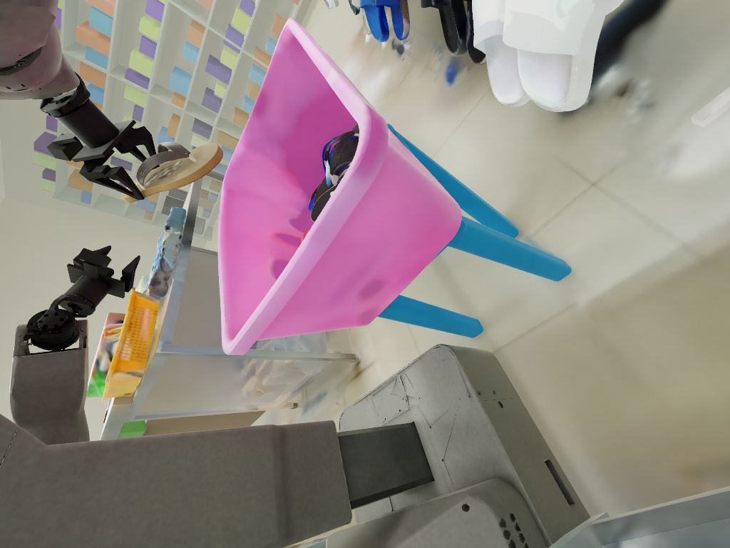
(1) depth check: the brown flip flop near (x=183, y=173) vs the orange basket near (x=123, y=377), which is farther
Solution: The orange basket.
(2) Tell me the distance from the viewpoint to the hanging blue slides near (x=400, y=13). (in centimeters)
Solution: 85 cm.
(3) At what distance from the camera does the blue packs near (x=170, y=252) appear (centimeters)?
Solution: 99 cm.
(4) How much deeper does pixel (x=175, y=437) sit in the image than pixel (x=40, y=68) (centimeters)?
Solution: 15 cm.
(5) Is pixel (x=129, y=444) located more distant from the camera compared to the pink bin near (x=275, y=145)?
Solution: No.
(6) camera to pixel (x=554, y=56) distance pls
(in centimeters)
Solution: 42 cm.
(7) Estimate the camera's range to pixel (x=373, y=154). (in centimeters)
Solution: 25 cm.
